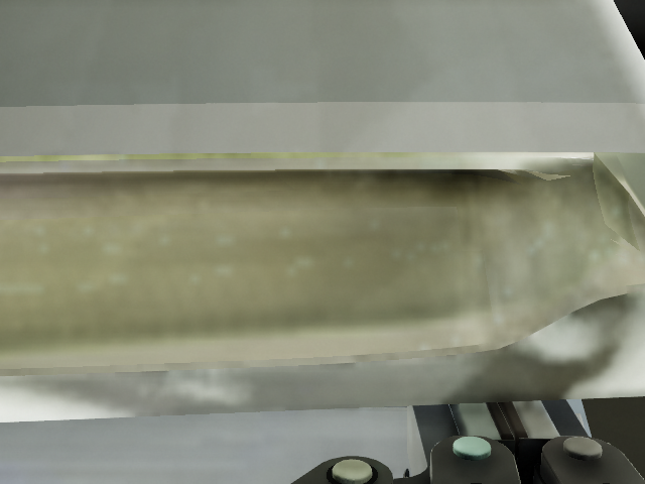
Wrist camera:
Depth of the point at (629,267) from the viewer?
(A) 0.059 meters
(B) 0.123 meters
Answer: B
Depth of the point at (194,465) from the viewer?
(A) 0.192 meters
(B) 0.126 meters
(C) 0.083 meters
Answer: A
Depth of the point at (159,85) from the viewer?
(A) 0.148 meters
(B) 0.279 meters
(C) 0.079 meters
Answer: A
Depth of the point at (545,468) from the viewer?
(A) 0.236 meters
(B) 0.122 meters
Answer: B
Depth of the point at (244,382) from the viewer?
(A) 0.220 meters
(B) 0.136 meters
(C) 0.084 meters
(D) 0.052 meters
Answer: B
